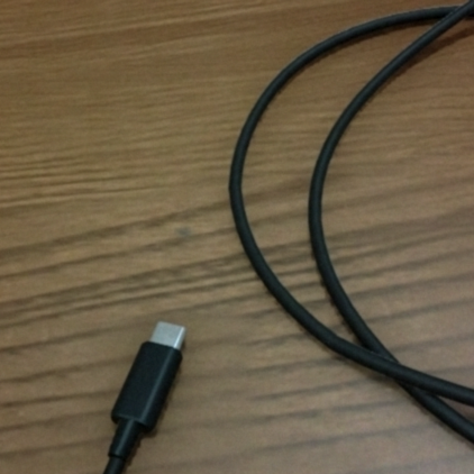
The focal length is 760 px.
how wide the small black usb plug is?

Looks like 0.012 m.

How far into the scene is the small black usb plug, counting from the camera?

0.191 m from the camera.

